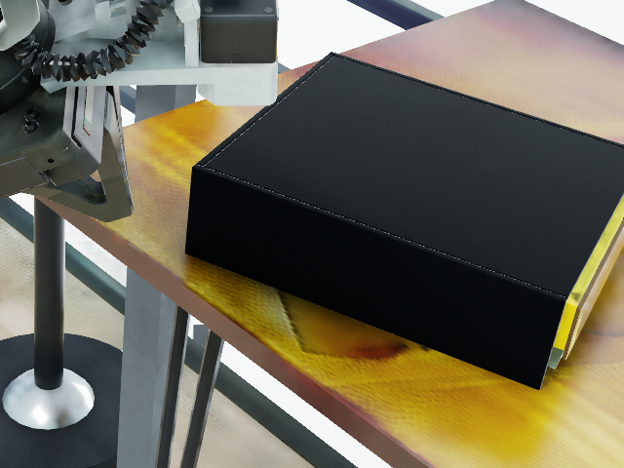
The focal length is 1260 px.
The straight-line distance between pixel 195,174 and the black box seen at 536,198 is twenty-two centimetres.
The black box seen at 536,198 lies at roughly eighty centimetres from the camera.
From where the picture was taken, pixel 145,226 is about eighty-four centimetres away.
The distance from the camera to pixel 195,174 comes out to seventy-nine centimetres.
The distance of pixel 145,226 from pixel 160,87 is about thirty-six centimetres.
Relative to pixel 260,137, pixel 160,87 is further back by thirty-five centimetres.
Checking pixel 482,48 against pixel 361,125, the farther from the camera turns out to be pixel 482,48.
